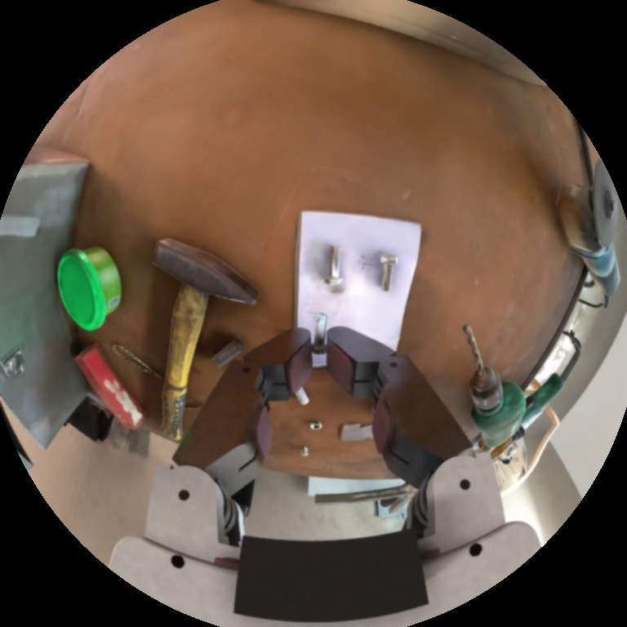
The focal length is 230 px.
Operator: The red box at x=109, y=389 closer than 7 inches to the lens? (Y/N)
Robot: N.
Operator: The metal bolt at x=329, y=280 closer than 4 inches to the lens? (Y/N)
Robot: N.
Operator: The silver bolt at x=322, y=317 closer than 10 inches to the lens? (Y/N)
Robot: Y.
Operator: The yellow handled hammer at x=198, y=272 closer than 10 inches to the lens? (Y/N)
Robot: Y.
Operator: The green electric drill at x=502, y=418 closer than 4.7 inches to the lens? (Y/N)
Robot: N.
